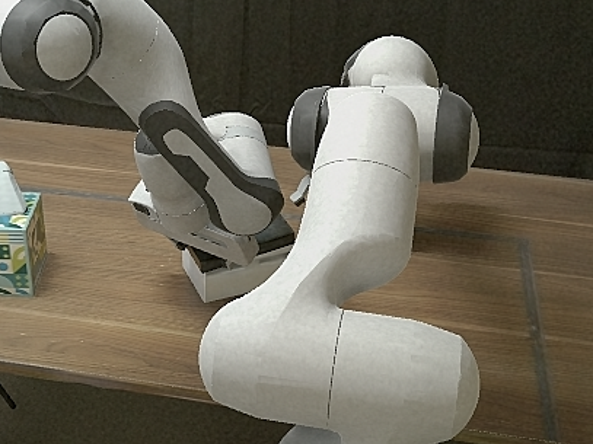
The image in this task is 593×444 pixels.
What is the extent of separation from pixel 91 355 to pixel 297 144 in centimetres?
51.9

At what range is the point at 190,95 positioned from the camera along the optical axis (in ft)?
3.640

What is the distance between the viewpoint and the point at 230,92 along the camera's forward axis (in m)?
1.880

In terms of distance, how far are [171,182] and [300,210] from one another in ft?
1.709

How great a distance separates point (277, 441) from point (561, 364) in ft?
3.815

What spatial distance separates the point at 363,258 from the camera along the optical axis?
34.70 inches

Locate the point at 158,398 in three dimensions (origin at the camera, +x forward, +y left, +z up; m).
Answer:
(2.531, 0.375, -0.476)

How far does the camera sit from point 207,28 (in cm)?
182.5

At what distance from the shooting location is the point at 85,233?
1.635 m

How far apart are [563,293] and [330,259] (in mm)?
805

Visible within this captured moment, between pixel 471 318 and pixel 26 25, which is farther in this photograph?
pixel 471 318

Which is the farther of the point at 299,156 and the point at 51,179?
the point at 51,179

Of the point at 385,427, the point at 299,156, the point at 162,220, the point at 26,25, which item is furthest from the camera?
the point at 162,220

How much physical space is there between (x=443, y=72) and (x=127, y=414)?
1273 millimetres

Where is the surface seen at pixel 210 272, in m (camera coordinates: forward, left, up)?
(1.459, 0.135, -0.080)

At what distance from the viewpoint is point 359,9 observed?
69.19 inches

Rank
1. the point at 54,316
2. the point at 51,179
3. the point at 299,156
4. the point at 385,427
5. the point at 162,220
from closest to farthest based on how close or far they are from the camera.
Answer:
the point at 385,427 → the point at 299,156 → the point at 162,220 → the point at 54,316 → the point at 51,179

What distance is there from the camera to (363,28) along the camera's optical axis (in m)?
1.777

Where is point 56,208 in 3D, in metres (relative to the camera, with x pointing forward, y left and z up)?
(1.698, 0.443, 0.024)

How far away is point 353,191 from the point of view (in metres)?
0.898

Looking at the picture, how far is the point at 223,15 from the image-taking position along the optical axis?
179.8cm

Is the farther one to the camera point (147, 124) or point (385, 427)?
point (147, 124)

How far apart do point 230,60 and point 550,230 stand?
689mm
